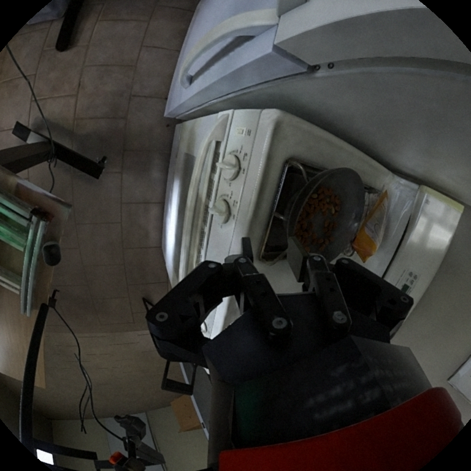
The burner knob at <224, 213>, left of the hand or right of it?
Left for the burner knob at <224, 213>.
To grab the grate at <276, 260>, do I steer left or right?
I'd say right.
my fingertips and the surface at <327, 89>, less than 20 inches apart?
yes
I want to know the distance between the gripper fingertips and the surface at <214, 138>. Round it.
My estimate: 12 inches.
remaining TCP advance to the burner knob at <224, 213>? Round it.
About 9 inches.
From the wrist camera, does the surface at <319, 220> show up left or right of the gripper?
I'm going with right.
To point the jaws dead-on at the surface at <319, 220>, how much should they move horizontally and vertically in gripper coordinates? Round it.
Go 6 inches to the right and 2 inches down.
